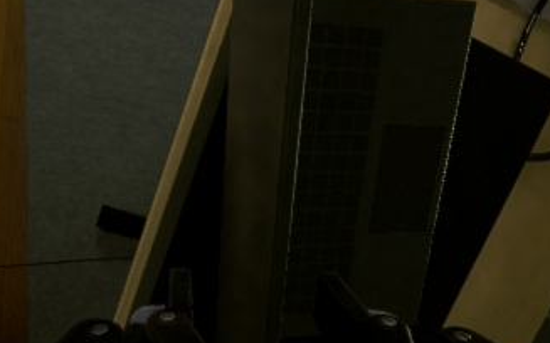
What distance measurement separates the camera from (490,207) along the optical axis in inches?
19.86

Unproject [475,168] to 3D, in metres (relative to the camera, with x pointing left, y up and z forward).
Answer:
(-0.205, -0.001, 0.484)

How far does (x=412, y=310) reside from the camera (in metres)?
0.48

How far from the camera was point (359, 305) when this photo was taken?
0.456ft

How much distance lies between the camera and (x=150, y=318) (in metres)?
0.11

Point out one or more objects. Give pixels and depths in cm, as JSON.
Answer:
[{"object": "laptop", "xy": [352, 174], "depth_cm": 41.1}]

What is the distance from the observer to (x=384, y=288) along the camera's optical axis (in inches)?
17.94

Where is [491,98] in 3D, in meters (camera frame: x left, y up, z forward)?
(-0.213, 0.072, 0.472)

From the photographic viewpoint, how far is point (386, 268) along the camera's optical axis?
0.45m

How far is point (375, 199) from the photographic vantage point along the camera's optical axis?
42.7 cm

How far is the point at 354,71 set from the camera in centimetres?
38.9
